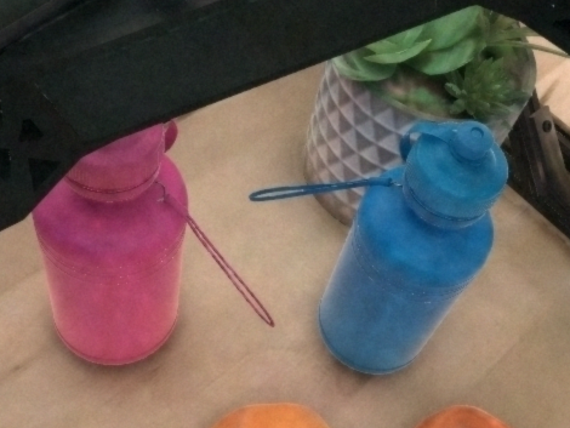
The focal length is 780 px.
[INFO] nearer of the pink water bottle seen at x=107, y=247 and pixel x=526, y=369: The pink water bottle seen at x=107, y=247.
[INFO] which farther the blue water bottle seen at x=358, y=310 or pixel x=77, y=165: The blue water bottle seen at x=358, y=310.
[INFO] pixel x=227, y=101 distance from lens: 59.4 cm.
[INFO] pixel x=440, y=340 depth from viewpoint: 50.7 cm.
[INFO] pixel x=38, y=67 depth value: 19.8 cm.
